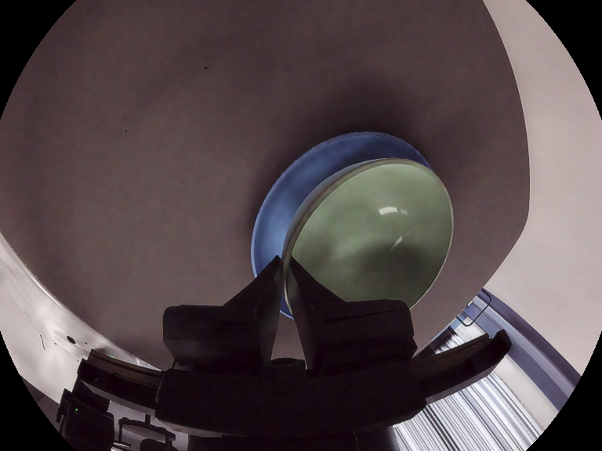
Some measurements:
Identify whichever of the spot at pixel (481, 266) and the spot at pixel (436, 215) lies farther from the camera.
A. the spot at pixel (436, 215)
B. the spot at pixel (481, 266)
-> B.
From this vantage point, how far off is the spot at pixel (198, 174)?
A. 9 centimetres
B. 16 centimetres
-> B.
Can you tell how much farther the camera is from the spot at pixel (143, 312) than from the spot at pixel (400, 48)?
A. 20 centimetres
B. 42 centimetres
C. 9 centimetres
D. 4 centimetres
-> D.
i need the depth for the spot at pixel (388, 290)
A. 28 centimetres
B. 43 centimetres
C. 12 centimetres
D. 18 centimetres
-> D.
Estimate the camera's range to the spot at pixel (384, 25).
A. 5 centimetres
B. 8 centimetres
C. 3 centimetres
D. 14 centimetres
-> D.
Measure how far the spot at pixel (481, 266) and the spot at pixel (198, 174) are from each other.
A. 96 centimetres
B. 51 centimetres
-> B.
Estimate, in the real 3D scene, the distance from the spot at pixel (143, 312) to the spot at pixel (436, 215).
A. 31 centimetres
B. 20 centimetres
C. 13 centimetres
D. 9 centimetres
-> A.
